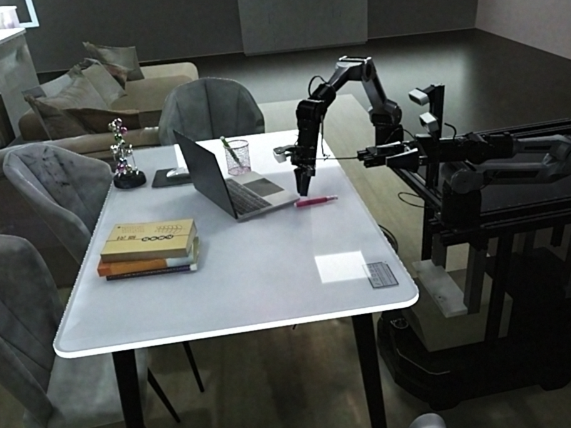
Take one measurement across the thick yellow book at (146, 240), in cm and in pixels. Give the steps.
Real span ≈ 21.3 cm
Edges: (105, 244), (194, 237)
Apparent span = √((194 - 105)² + (244 - 237)²) = 89 px
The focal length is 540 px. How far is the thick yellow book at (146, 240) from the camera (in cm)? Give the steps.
Distance = focal length · real span / apparent span = 540 · 21.3 / 89 = 129.2 cm
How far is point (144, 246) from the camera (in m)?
1.287
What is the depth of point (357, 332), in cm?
126.3
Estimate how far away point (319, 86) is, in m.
1.450
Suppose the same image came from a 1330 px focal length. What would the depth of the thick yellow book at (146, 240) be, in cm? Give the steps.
Distance = focal length · real span / apparent span = 1330 · 21.3 / 89 = 318.3 cm
